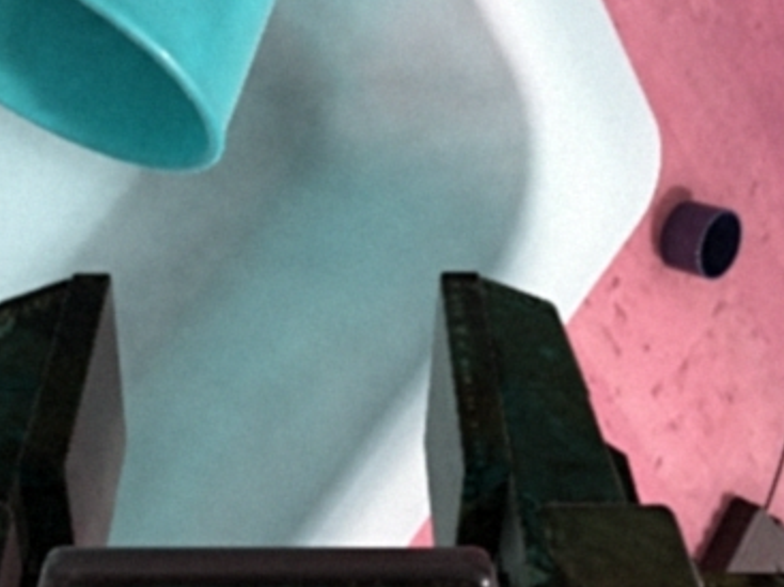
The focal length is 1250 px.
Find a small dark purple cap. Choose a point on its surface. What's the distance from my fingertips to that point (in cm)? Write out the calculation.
Where the fingertips would meet: at (272, 361), depth ≈ 15.1 cm
Small dark purple cap: at (686, 235), depth ≈ 36.6 cm
Forward = object depth − fingertip depth = 36.6 − 15.1 = 21.5 cm
Right of the fingertips ≈ 12.1 cm
Down from the fingertips ≈ -2.6 cm
Total distance = √(forward² + right² + down²) = √(21.5² + 12.1² + (-2.6)²) = 24.8 cm
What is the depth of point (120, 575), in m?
0.077
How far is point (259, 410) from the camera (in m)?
0.221
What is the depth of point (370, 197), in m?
0.238
